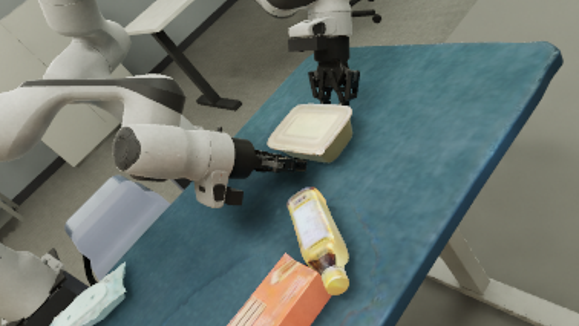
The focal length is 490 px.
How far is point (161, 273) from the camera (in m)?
0.993
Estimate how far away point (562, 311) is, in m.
1.239
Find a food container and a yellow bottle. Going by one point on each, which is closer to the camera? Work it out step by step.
Food container: at (336, 147), depth: about 93.2 cm
Yellow bottle: at (322, 231), depth: about 73.0 cm
Comparison: 73.0 < 93.2
Closer to the camera: yellow bottle
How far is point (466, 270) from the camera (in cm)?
131.4
